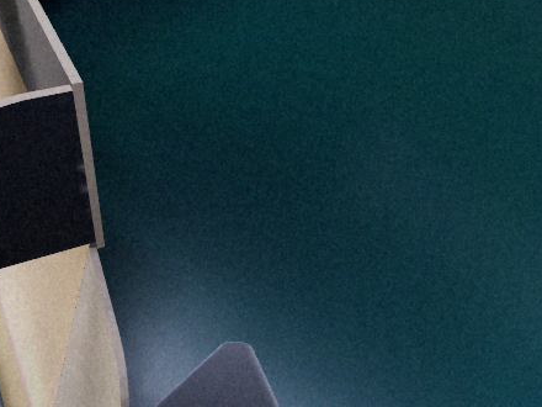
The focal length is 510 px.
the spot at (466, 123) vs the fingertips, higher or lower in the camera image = Higher.
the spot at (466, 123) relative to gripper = Right 11 cm, then up 0 cm, then forward 20 cm.
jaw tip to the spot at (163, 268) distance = 14 cm.
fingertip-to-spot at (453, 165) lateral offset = Right 9 cm.
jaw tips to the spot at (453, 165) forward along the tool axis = 18 cm.
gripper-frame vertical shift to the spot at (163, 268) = Down 5 cm.
